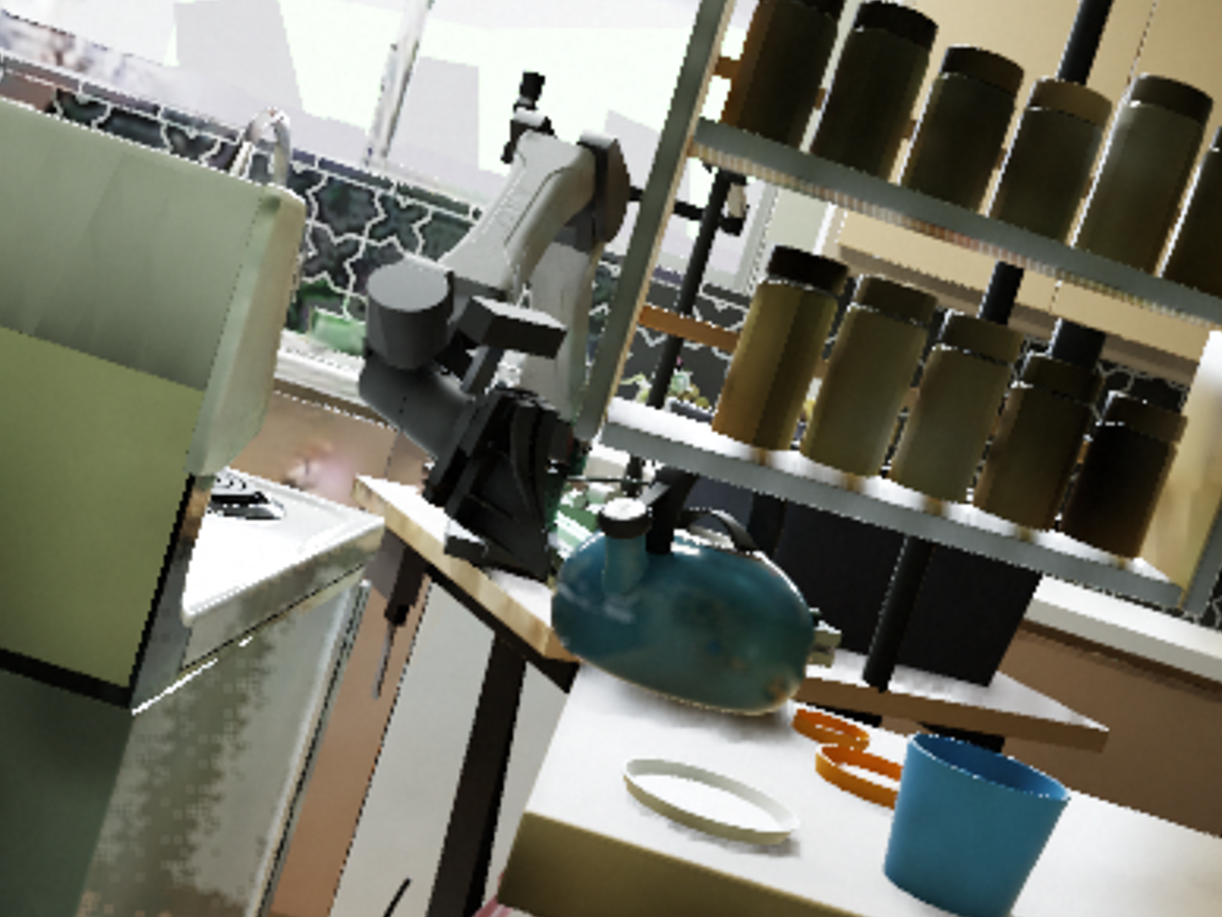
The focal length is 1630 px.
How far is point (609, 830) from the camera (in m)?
0.806
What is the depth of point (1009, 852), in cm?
84.6
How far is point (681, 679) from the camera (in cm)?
113.8
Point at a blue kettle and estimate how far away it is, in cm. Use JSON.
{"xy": [644, 638], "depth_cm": 113.5}
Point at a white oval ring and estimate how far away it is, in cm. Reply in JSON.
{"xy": [754, 814], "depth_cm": 91.1}
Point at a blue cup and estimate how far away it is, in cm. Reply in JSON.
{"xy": [952, 814], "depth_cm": 84.4}
